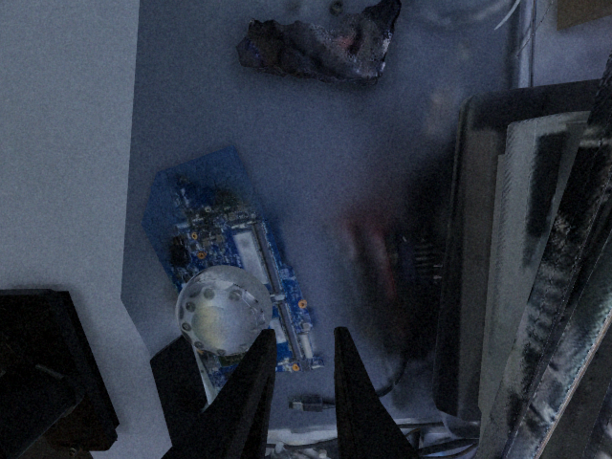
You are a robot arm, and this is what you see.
The blue motherboard near (226, 217) and the black usb cable near (304, 402) differ in depth, and the closer of them is the blue motherboard.
Pixel (212, 232) has a depth from the camera of 0.21 m.
Looking through the camera, pixel (542, 400) is about 0.08 m away.
The distance between the lens and pixel (220, 216) is 0.20 m.
The Euclidean distance from the black usb cable near (304, 402) to the blue motherboard near (226, 217) measures 0.21 m.
The estimated depth of pixel (63, 448) from the camera is 0.28 m.
The real-world distance between pixel (220, 216) and pixel (454, 450) is approximately 0.35 m.
